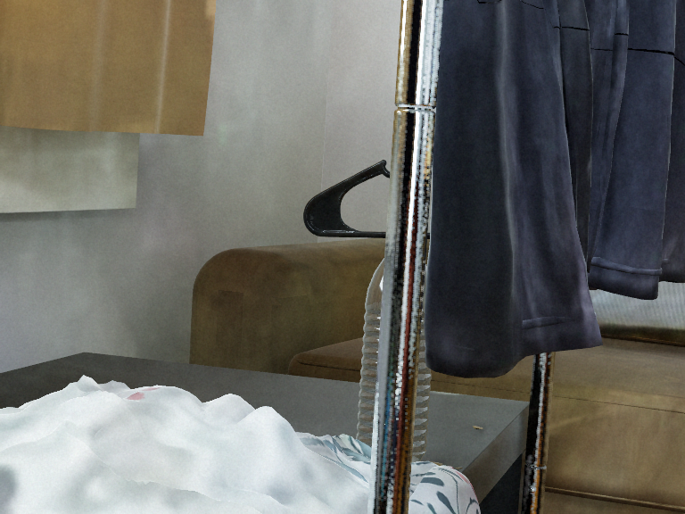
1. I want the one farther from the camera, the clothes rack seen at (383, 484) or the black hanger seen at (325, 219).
The black hanger.
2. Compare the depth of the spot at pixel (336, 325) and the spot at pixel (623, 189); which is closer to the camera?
The spot at pixel (623, 189).
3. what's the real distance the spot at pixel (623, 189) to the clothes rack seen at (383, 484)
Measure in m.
0.360 metres.
